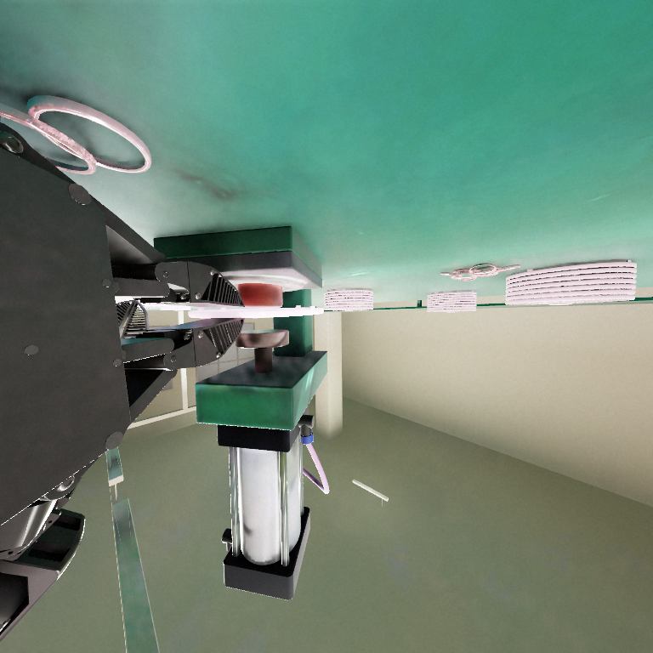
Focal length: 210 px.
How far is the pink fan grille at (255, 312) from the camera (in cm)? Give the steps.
Actual span ≈ 12.4 cm
Endpoints: (188, 314), (323, 310)
Apparent span = √((323 − 188)² + (314 − 310)²) = 135 px
Depth = focal length × actual span / apparent span = 210 × 12.4 / 135 = 19.3 cm
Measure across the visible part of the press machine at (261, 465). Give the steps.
Actual span ≈ 27.0 cm
Endpoints: (260, 330), (263, 595)
Apparent span = √((263 − 260)² + (595 − 330)²) = 265 px
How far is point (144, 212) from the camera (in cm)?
14.0
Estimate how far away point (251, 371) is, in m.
0.245
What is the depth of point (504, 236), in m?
0.192
